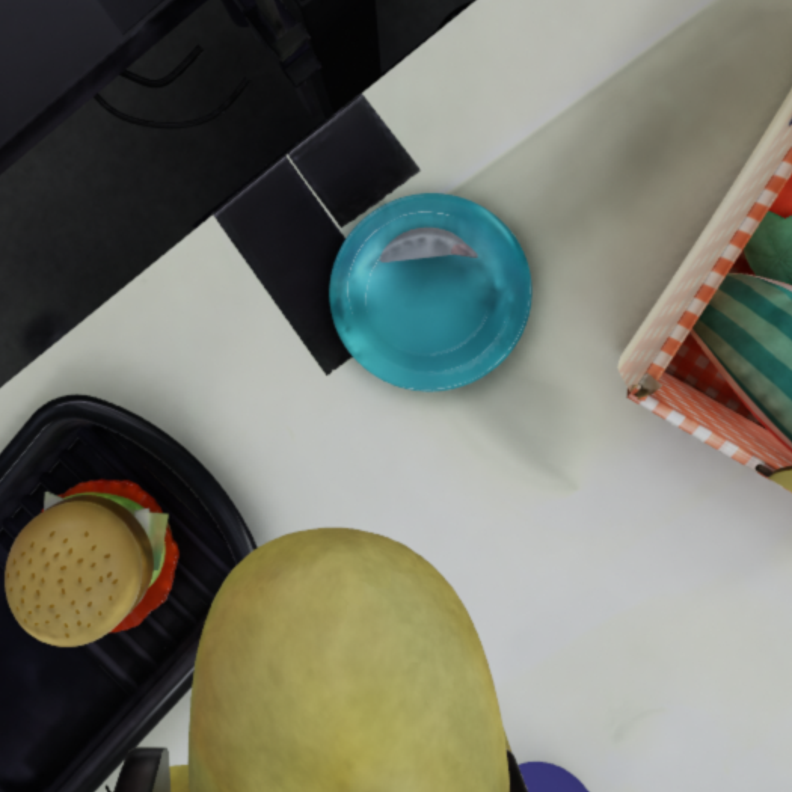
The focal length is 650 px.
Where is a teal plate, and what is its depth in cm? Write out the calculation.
Position in the image: (462, 296)
Endpoints: (359, 363), (502, 220)
Span in the image = √((502 − 359)² + (363 − 220)²) = 202 px
Physical span ≈ 9.9 cm
Distance = focal length × physical span ÷ span in the image = 650 × 9.9 ÷ 202 = 31.9 cm
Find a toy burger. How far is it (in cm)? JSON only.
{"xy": [128, 545], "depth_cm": 30.3}
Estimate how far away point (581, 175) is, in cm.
32.1
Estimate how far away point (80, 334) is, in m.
0.361
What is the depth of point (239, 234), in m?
0.347
